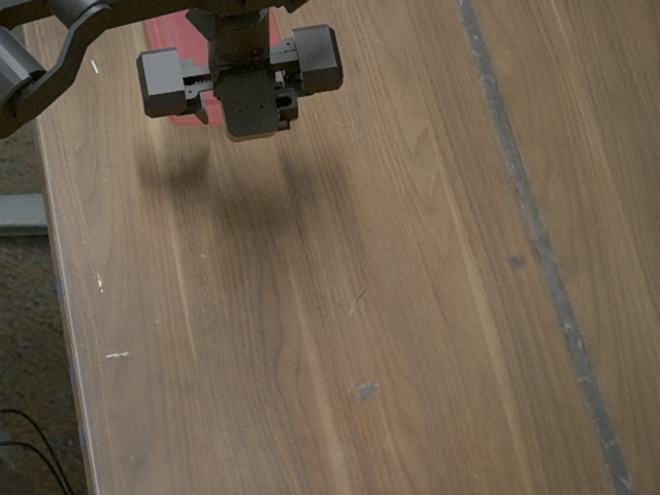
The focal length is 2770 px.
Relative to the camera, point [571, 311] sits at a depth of 261 centimeters.
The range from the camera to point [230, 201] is 261 centimeters.
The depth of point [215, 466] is 241 centimeters.
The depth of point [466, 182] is 270 centimeters.
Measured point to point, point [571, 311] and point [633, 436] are 15 centimeters apart.
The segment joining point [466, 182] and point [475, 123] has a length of 8 centimeters.
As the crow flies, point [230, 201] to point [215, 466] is 31 centimeters.
